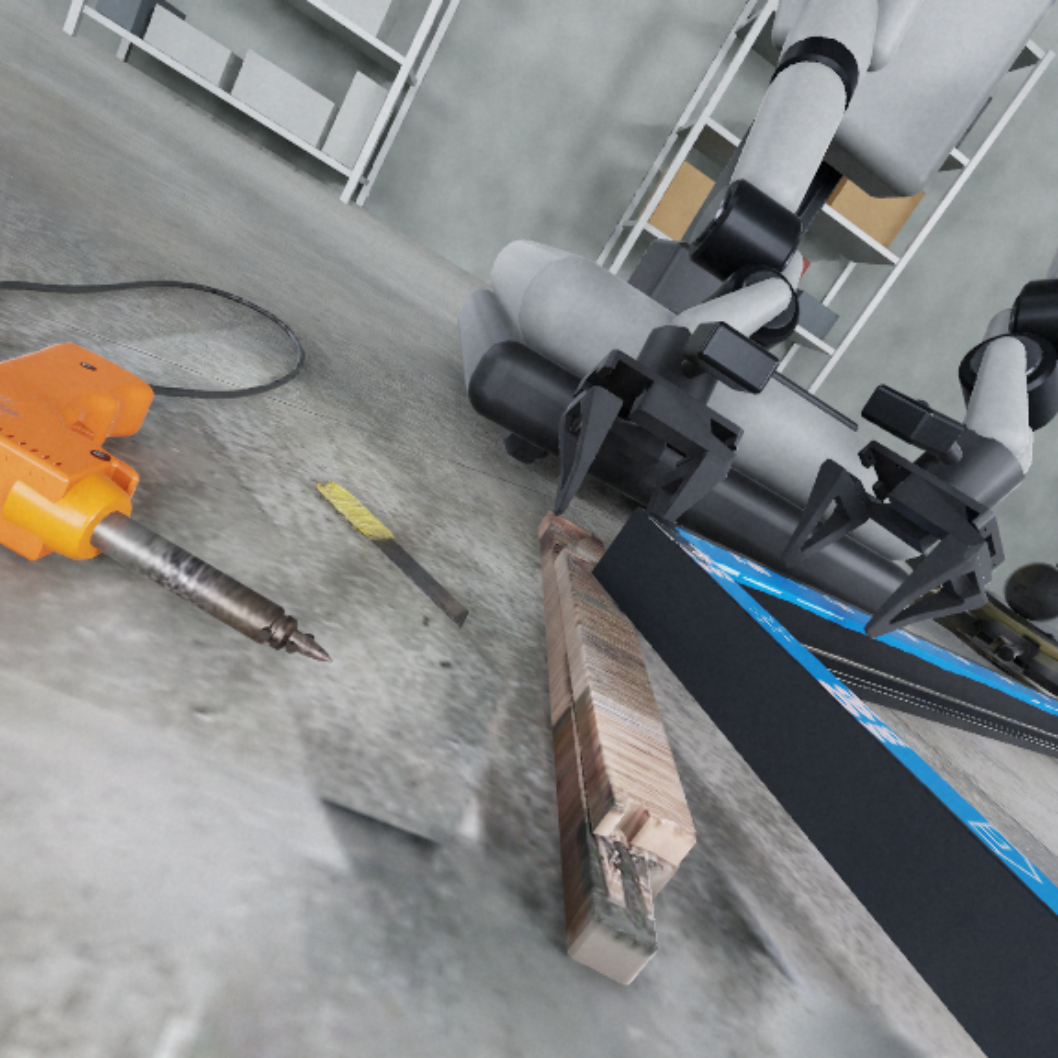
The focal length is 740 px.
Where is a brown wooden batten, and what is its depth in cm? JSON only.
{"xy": [607, 818], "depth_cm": 24.1}
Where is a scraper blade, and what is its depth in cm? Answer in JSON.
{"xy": [445, 601], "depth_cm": 36.7}
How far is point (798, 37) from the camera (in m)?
0.573
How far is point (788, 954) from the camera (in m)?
0.275
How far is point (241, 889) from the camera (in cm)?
17.9
